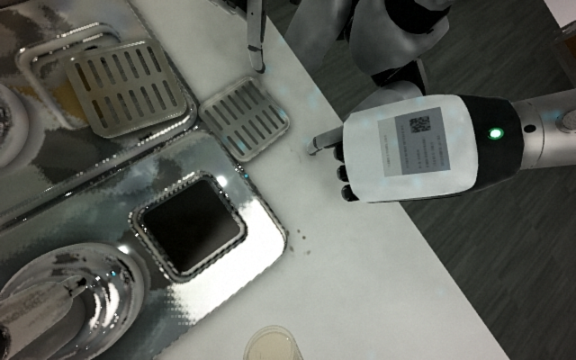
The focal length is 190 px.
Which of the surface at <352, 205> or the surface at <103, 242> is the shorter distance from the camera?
the surface at <103, 242>
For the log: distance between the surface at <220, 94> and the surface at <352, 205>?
10 inches
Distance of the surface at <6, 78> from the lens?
8 inches
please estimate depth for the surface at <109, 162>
9 inches
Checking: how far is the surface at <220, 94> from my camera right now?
10 inches
